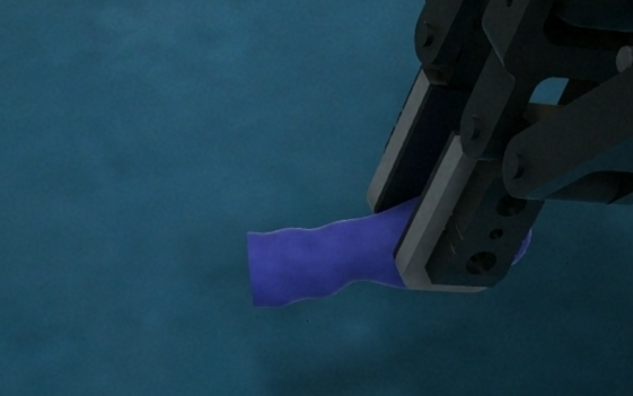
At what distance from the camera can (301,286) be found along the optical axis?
49.6 cm

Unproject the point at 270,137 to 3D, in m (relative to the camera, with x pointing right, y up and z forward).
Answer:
(-0.011, 0.014, 0.570)

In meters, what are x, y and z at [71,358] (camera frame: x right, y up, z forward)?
(-0.053, -0.035, 0.526)

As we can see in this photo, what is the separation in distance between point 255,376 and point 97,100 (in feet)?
0.318

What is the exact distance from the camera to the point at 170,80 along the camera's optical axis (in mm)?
585

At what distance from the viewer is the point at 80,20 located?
0.603m

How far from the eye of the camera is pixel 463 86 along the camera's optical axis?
1.601 feet

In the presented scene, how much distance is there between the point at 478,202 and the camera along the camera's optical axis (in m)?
0.472

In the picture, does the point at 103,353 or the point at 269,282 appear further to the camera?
the point at 103,353

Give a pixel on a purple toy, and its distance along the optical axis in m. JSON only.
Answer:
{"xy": [330, 261], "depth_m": 0.495}

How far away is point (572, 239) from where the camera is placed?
0.540 metres

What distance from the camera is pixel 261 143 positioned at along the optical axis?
1.864ft

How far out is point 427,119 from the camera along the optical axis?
489 millimetres

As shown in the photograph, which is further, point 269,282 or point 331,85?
point 331,85

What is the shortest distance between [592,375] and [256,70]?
4.88 inches

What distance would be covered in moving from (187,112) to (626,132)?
182mm

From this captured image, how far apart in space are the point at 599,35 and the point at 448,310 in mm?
94

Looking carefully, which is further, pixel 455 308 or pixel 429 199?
pixel 455 308
